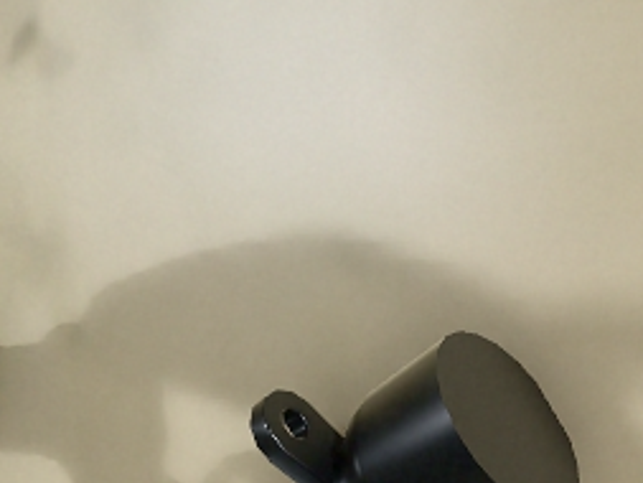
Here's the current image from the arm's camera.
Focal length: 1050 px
How far back from the lens is point (x=357, y=438)?
(A) 36.1 centimetres
(B) 21.7 centimetres
(C) 13.1 centimetres
(C)
How far apart are point (x=407, y=466) and point (x=415, y=364) in real space, point to point?
1.3 centimetres.
Estimate the distance from the camera to point (x=415, y=364).
(A) 13.1 centimetres
(B) 27.0 centimetres
(A)
10 centimetres — is point (x=527, y=405) closer than that to the camera?
(A) No
(B) Yes
(A)
Depth to point (x=273, y=443), please.
(A) 24.1 centimetres
(B) 7.5 centimetres
(C) 13.5 centimetres
(C)
I need the actual distance from point (x=357, y=438) to point (x=273, y=443), not the on-screen one.
1.1 centimetres.
